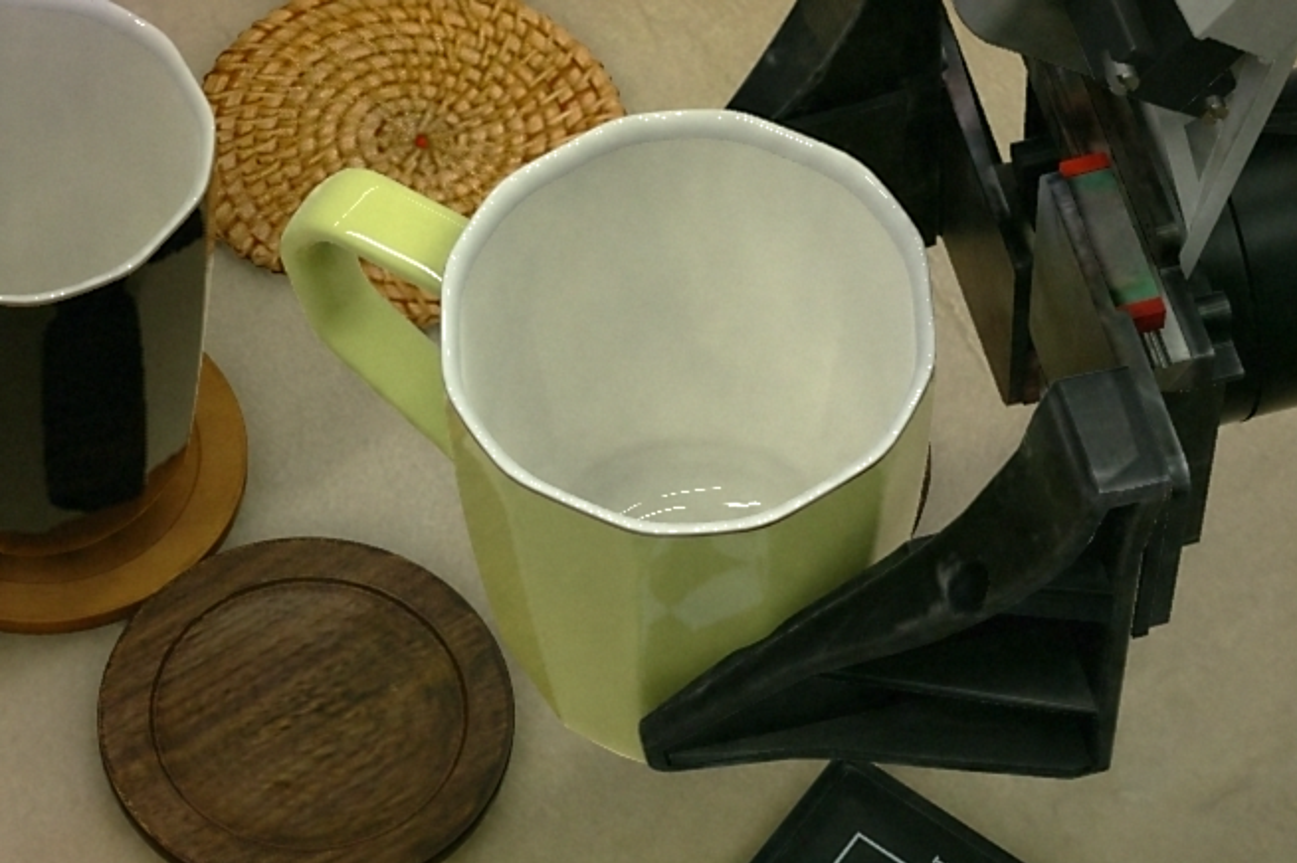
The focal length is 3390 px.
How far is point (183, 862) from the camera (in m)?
0.719
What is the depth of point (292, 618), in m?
0.756
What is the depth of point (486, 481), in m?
0.552
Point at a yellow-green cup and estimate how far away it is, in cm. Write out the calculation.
Pixel: (690, 280)
Opposite edges: (457, 487), (904, 212)
Span in pixels = √((904 − 457)² + (487 − 212)²) = 525 px
Actual span ≈ 8.8 cm
Depth = focal length × actual span / span in pixels = 3390 × 8.8 / 525 = 56.8 cm
